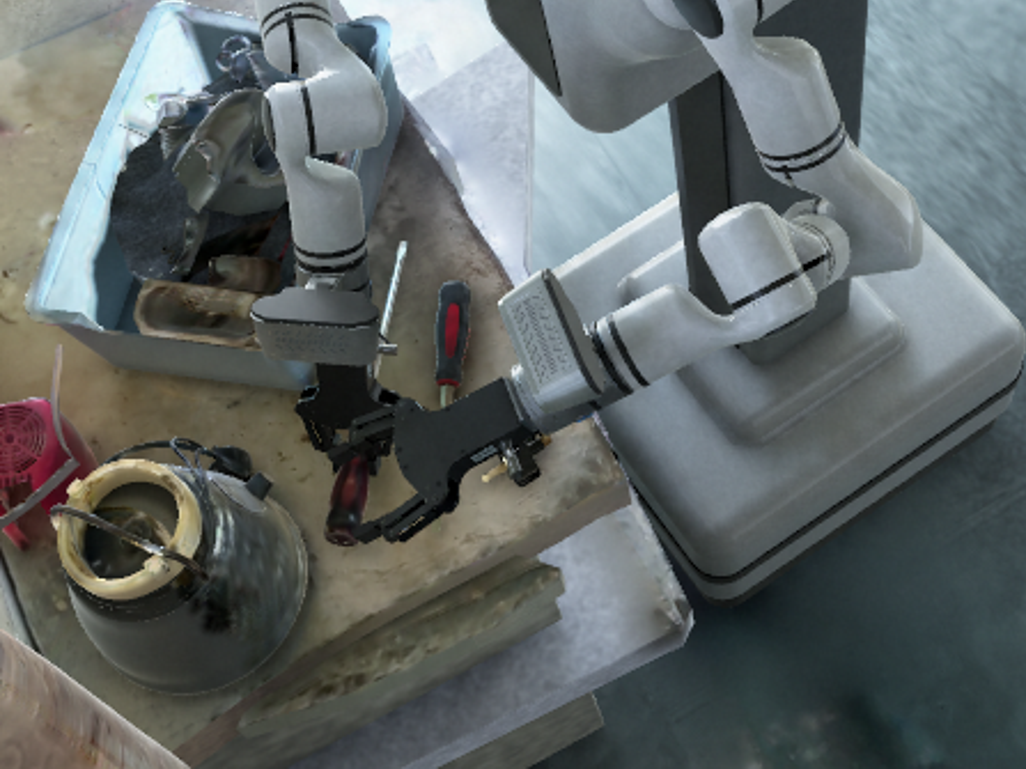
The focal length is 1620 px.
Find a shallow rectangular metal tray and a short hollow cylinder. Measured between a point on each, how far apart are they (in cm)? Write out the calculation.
Shallow rectangular metal tray: at (154, 304), depth: about 143.5 cm
Short hollow cylinder: at (242, 278), depth: about 143.7 cm
Difference in the image plane: about 8.0 cm
Depth difference = 143.7 - 143.5 = 0.2 cm
Total distance = sqrt(difference in the image plane^2 + depth difference^2) = sqrt(8.0^2 + 0.2^2) = 8.0 cm
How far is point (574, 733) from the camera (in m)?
2.255
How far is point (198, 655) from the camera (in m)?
1.319
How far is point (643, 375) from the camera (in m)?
1.130
